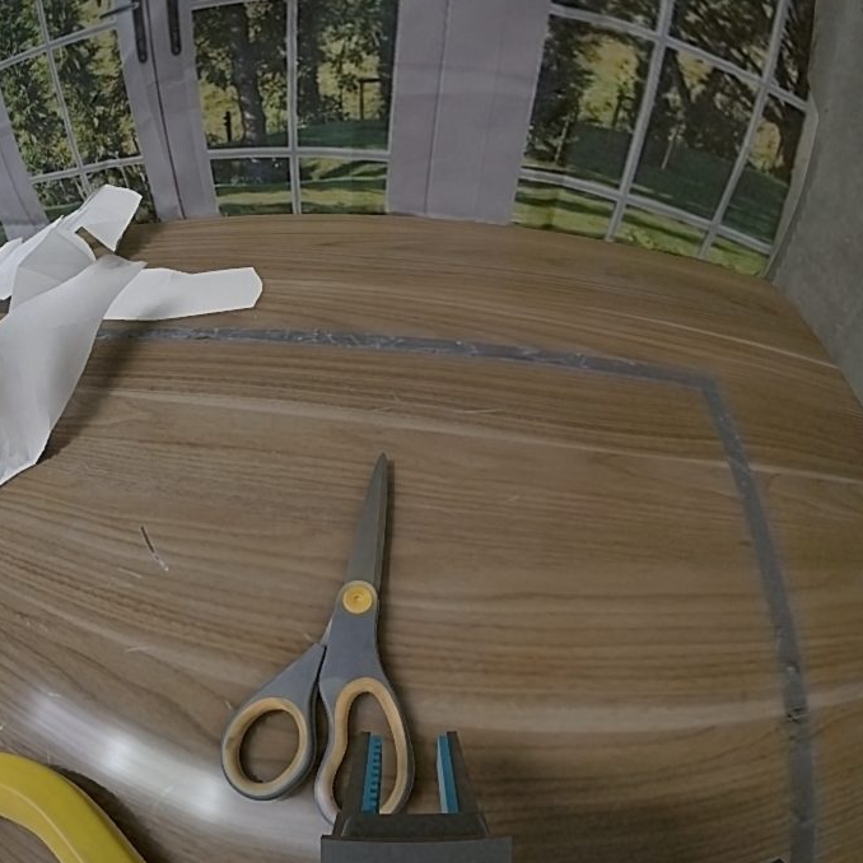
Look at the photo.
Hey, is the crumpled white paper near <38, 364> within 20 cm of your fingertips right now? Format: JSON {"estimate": false}
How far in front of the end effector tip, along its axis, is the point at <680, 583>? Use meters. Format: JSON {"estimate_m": 0.080}
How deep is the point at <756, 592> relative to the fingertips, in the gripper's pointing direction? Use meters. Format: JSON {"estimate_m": 0.072}
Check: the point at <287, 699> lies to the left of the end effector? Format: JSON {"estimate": true}
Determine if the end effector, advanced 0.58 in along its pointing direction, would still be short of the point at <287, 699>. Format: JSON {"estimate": true}
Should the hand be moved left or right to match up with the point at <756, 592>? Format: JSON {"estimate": "right"}
